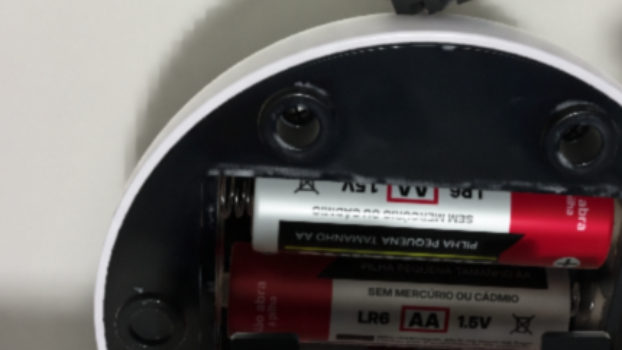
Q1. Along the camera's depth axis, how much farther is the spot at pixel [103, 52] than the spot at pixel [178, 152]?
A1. 7.8 cm

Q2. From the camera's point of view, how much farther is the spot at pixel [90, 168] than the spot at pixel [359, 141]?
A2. 7.6 cm

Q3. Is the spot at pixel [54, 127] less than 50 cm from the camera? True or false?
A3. true

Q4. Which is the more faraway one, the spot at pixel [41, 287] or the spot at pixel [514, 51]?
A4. the spot at pixel [41, 287]

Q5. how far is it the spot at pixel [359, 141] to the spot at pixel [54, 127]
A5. 9.6 cm

